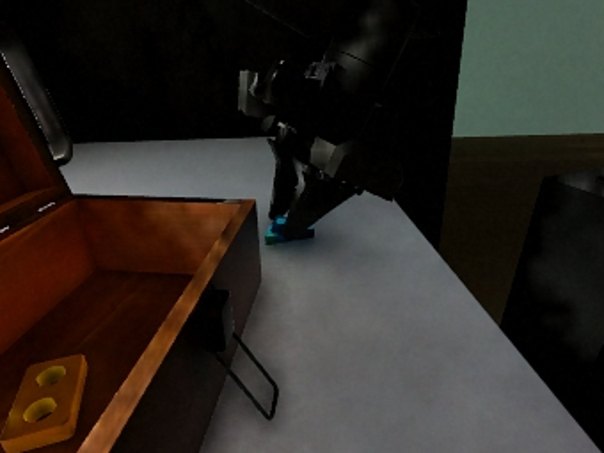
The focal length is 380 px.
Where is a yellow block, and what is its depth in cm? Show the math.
Position in the image: (70, 373)
Edges: (31, 449), (67, 357)
Apparent size = √((67 − 31)² + (449 − 357)²) = 99 px
Actual size ≈ 4.5 cm
Depth = focal length × actual size / apparent size = 380 × 4.5 / 99 = 17.3 cm
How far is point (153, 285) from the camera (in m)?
0.270
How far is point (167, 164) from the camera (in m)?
0.581
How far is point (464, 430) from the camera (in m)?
0.174
